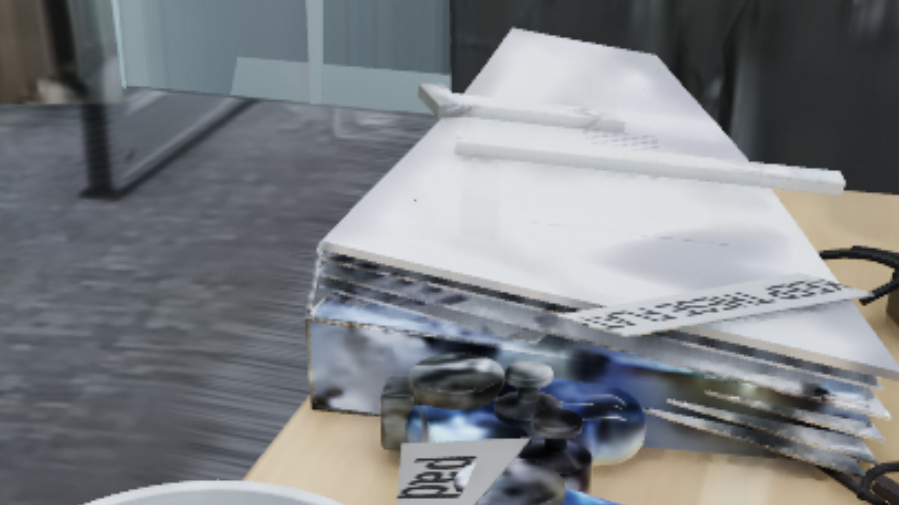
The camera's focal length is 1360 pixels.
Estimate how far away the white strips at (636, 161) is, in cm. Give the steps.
Real span ≈ 18.4 cm
Edges: (456, 142), (845, 184)
Span in pixels = sqrt((845 - 456)^2 + (184 - 142)^2) = 391 px
Distance = focal length * real span / span in pixels = 1360 * 18.4 / 391 = 64.0 cm
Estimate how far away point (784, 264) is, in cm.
58.2
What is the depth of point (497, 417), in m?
0.52
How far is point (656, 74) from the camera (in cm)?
76.5
